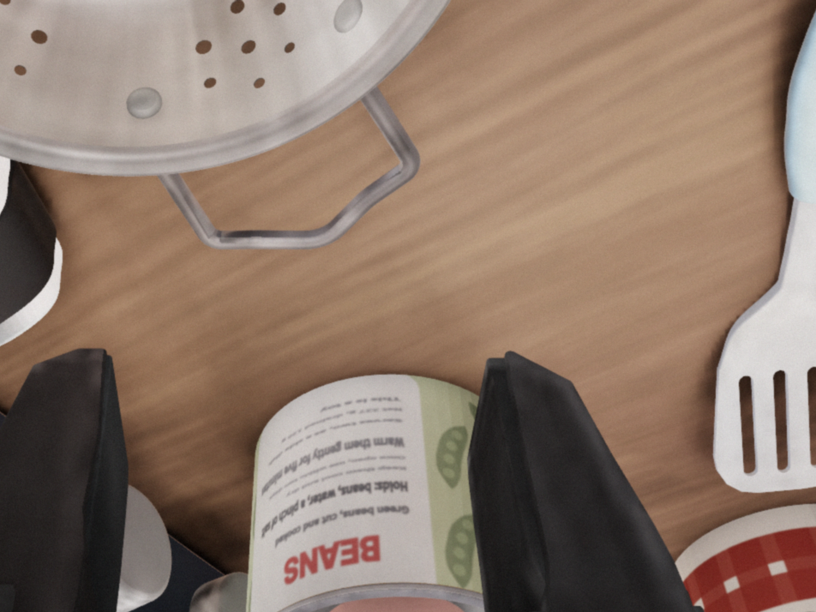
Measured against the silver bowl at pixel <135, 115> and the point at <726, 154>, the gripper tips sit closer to the silver bowl at pixel <135, 115>.
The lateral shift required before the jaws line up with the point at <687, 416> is 93 millimetres to the right.
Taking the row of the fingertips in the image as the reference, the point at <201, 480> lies below it.
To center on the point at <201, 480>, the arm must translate left.
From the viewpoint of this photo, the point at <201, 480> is 264 millimetres away.
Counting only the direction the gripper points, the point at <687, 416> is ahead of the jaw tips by 64 millimetres.
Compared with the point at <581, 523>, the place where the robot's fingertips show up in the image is higher.
